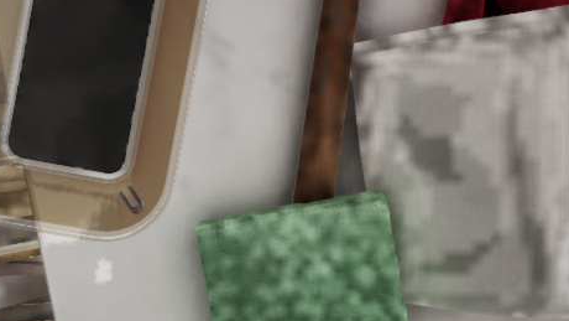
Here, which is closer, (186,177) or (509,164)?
(509,164)

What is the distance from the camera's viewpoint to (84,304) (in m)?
0.20

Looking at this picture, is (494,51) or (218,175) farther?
(218,175)

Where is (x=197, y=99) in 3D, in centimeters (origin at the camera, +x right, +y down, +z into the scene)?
(-3.4, -2.3, 21.1)

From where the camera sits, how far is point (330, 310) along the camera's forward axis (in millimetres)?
196

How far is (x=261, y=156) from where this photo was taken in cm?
21.8

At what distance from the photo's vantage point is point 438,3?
0.774ft

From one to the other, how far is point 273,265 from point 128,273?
0.06 meters

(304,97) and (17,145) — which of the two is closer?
(17,145)

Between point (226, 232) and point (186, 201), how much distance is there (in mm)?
27

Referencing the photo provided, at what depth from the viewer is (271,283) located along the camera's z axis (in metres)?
0.20

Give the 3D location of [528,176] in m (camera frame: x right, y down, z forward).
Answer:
(0.079, 0.005, 0.188)

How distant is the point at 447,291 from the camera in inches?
8.17

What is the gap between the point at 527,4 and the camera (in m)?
0.21

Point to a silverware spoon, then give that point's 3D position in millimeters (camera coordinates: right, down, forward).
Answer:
[16, 285], at (-180, 84, 350)

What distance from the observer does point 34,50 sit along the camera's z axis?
192 millimetres

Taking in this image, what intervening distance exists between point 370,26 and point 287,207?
0.08m

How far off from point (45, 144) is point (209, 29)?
0.08 metres
